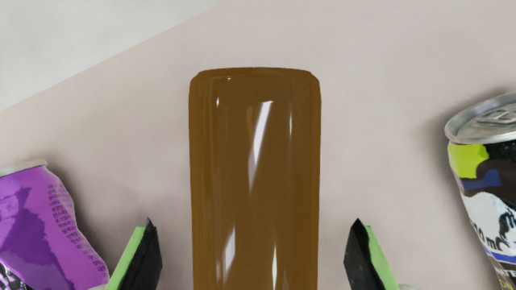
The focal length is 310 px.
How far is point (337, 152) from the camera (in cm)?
15.8
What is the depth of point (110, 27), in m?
1.005
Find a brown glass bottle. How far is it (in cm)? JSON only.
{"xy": [264, 182], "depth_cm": 10.4}
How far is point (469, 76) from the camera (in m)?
0.153
